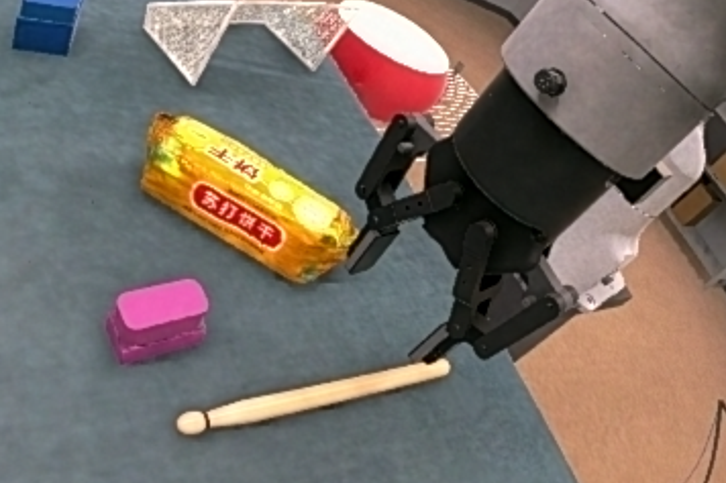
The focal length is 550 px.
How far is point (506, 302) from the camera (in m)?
0.66
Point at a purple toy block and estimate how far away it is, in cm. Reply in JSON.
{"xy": [139, 331], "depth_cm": 31.1}
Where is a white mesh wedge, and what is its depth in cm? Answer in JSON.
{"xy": [160, 7], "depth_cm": 51.1}
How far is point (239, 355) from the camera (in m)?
0.39
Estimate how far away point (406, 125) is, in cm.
28.0
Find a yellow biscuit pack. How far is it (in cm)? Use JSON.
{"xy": [284, 233], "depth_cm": 41.4}
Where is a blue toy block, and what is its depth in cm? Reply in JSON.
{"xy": [52, 7], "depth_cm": 40.0}
